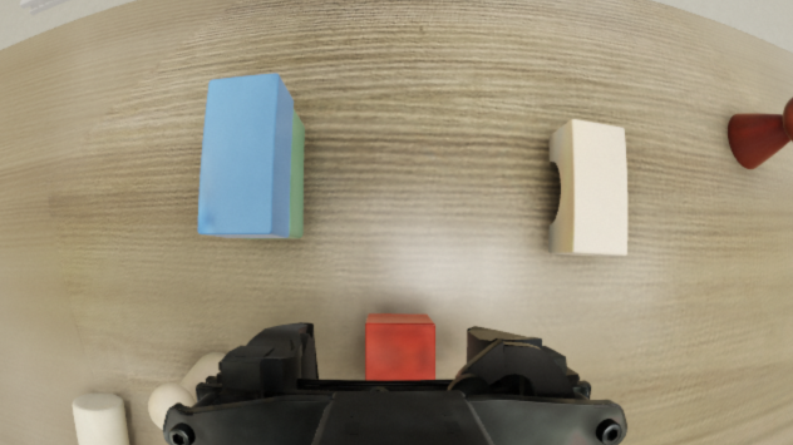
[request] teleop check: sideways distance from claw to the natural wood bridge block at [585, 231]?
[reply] For the natural wood bridge block at [585, 231]: 85 millimetres to the right.
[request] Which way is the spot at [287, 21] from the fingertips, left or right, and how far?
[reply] 55 millimetres to the left, roughly.
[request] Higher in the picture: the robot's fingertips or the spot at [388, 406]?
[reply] The robot's fingertips are higher in the picture.
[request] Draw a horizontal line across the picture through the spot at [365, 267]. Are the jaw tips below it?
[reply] Yes.
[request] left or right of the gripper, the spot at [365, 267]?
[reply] Should be left.
